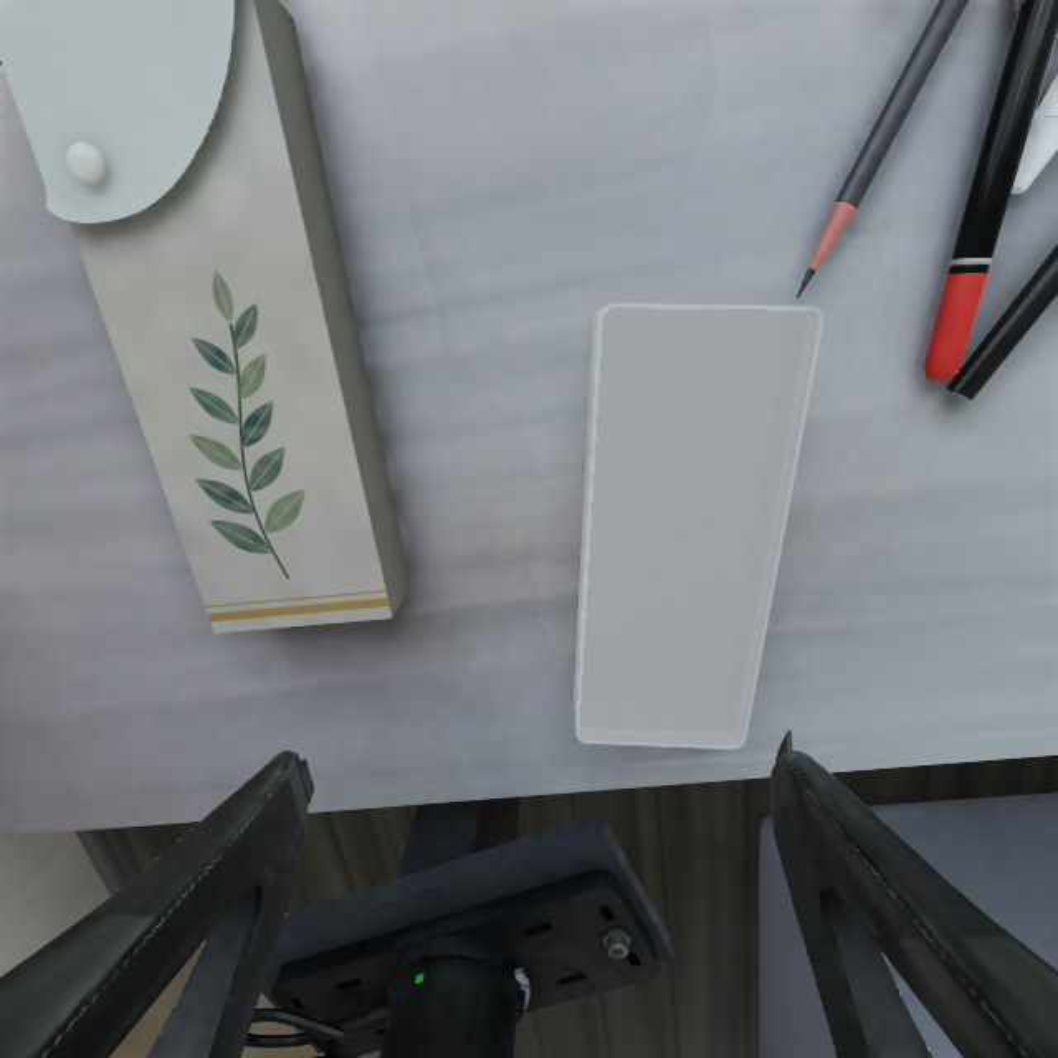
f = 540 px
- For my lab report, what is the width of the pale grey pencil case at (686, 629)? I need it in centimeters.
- about 7.0cm
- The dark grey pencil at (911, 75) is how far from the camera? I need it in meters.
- about 0.158m
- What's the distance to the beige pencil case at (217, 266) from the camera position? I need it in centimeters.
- about 16.2cm
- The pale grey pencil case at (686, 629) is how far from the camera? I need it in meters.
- about 0.202m
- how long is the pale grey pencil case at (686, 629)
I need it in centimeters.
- about 16.5cm
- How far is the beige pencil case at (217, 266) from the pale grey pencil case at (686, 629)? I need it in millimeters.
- about 195mm
